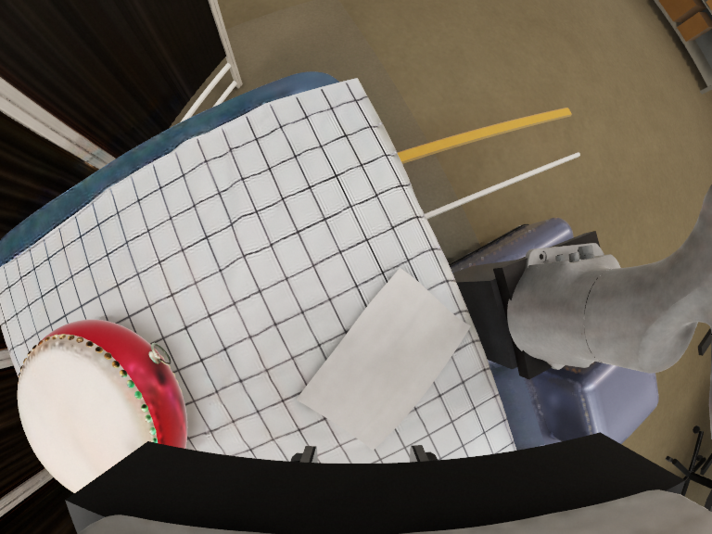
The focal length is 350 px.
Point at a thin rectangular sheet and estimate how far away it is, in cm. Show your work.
Position in the image: (367, 401)
Edges: (338, 425), (435, 297)
Size in the image = √((435 - 338)² + (425 - 297)²) = 161 px
Physical size ≈ 21.6 cm
Distance = focal length × physical size / size in the image = 350 × 21.6 / 161 = 47.0 cm
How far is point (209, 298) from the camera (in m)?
0.423
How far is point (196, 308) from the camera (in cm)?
42.0
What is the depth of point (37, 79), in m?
0.384
